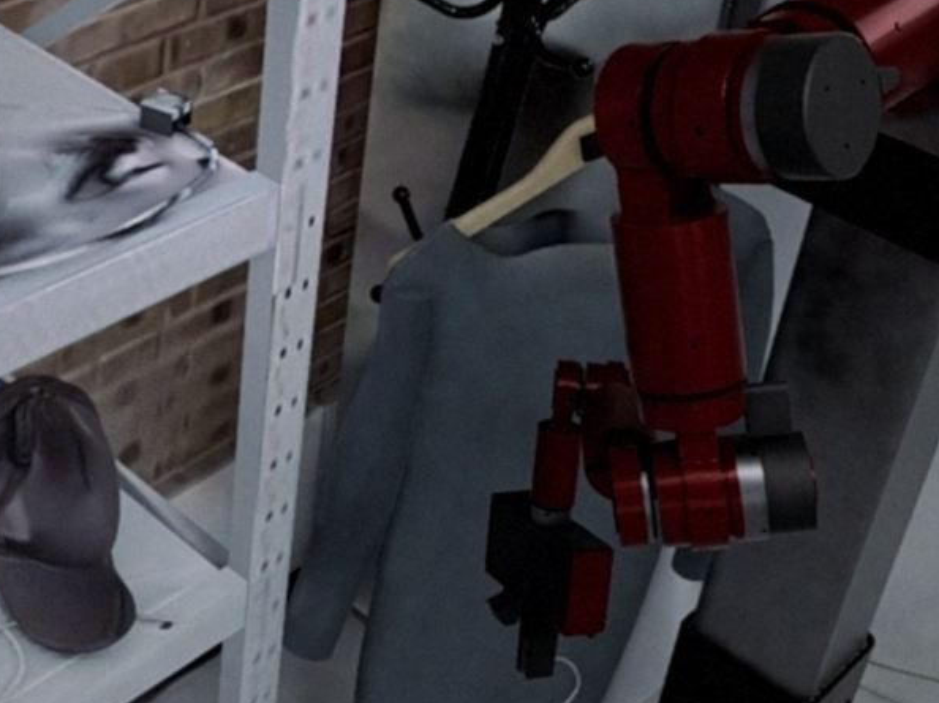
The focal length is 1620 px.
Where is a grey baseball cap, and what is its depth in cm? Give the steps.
Pixel: (54, 425)
Edge pixels: (28, 374), (66, 653)
Size in the image = sqrt((66 - 28)^2 + (653 - 374)^2) = 282 px
True size: about 25.6 cm
Depth = focal length * true size / size in the image = 1620 * 25.6 / 282 = 147.1 cm
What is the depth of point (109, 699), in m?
1.38
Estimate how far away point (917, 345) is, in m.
1.47
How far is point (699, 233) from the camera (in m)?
1.15
